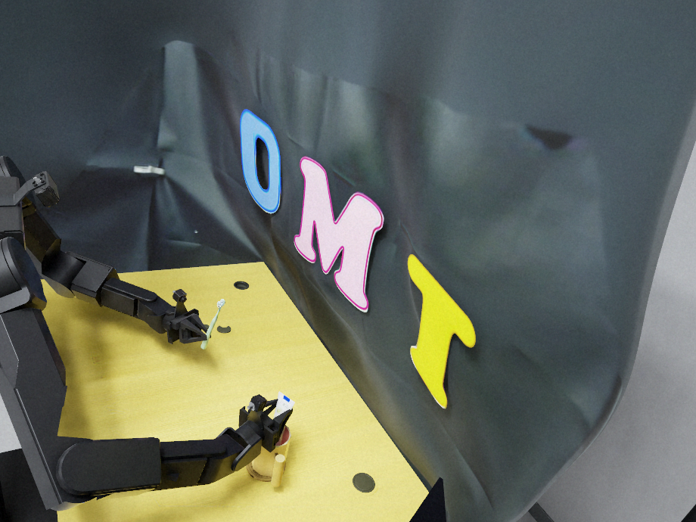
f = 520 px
depth reading for the spot at [651, 195]: 2.0 feet
depth of the spot at [644, 433]: 5.8 feet
viewer distance to the spot at [121, 20]: 5.9 feet
3D distance between the spot at [121, 20] and the spot at [79, 228]: 2.7 feet
farther from camera (the spot at [79, 228] vs the spot at [363, 184]): the spot at [79, 228]
